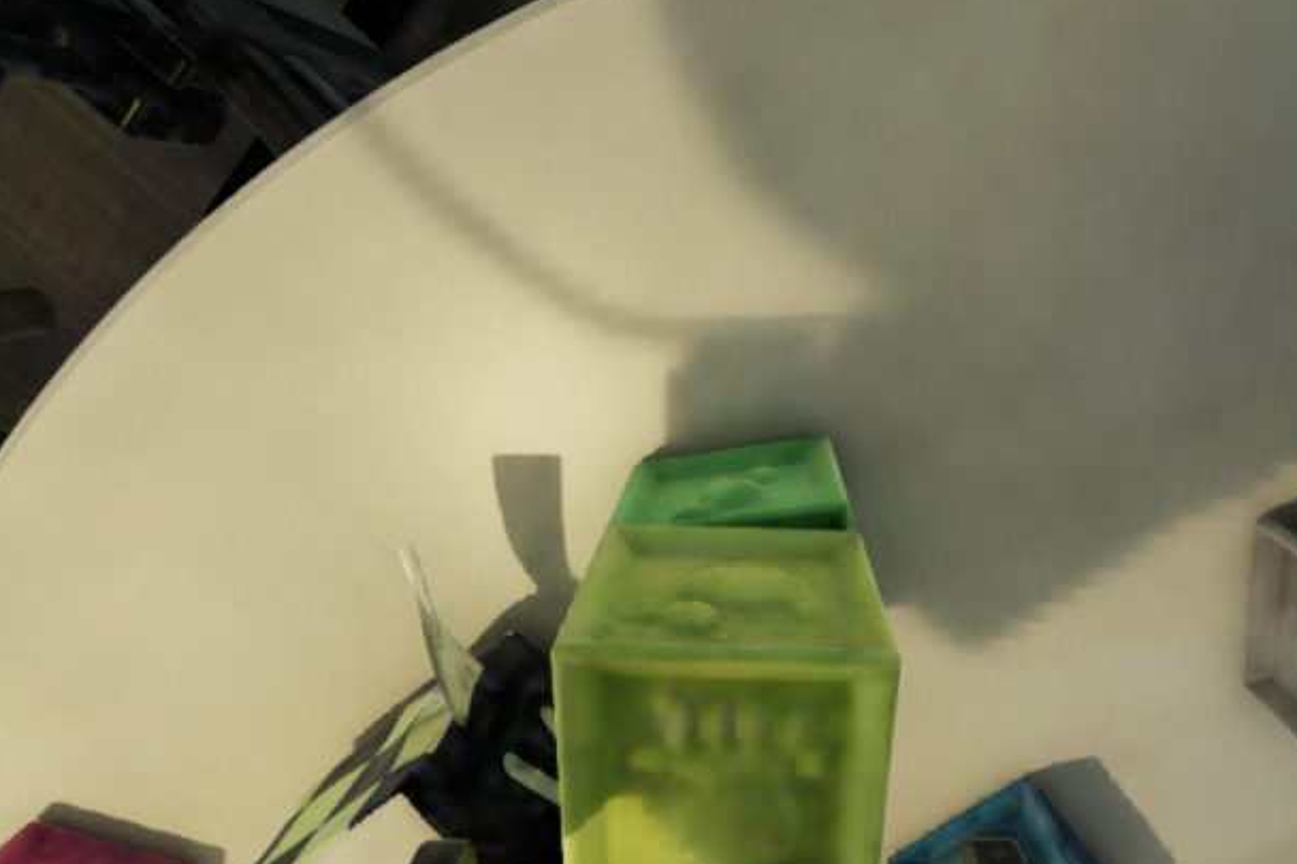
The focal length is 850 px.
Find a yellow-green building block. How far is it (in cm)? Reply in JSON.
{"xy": [739, 732], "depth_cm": 13.9}
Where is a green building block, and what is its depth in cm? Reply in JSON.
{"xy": [760, 472], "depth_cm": 21.4}
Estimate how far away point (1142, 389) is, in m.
0.224
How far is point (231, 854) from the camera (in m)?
0.282
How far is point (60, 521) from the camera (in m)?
0.241
